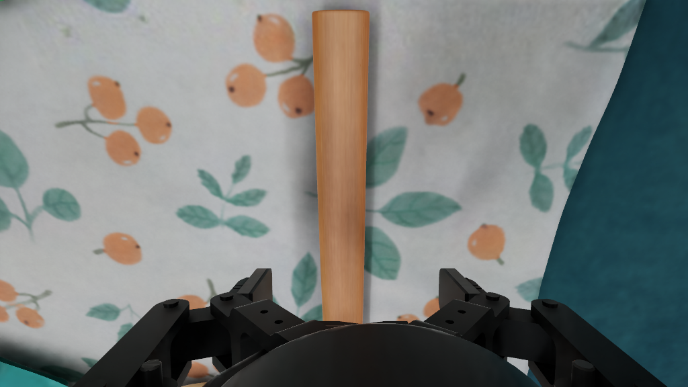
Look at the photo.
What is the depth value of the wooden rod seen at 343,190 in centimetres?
Approximately 18.1 centimetres.
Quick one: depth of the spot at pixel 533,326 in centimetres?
Approximately 12.2 centimetres.
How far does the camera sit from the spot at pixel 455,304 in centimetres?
Approximately 11.4 centimetres.
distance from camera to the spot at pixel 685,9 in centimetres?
Approximately 17.2 centimetres.
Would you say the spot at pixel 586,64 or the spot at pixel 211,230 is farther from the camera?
The spot at pixel 211,230.
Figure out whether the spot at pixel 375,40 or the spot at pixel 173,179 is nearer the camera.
The spot at pixel 375,40.
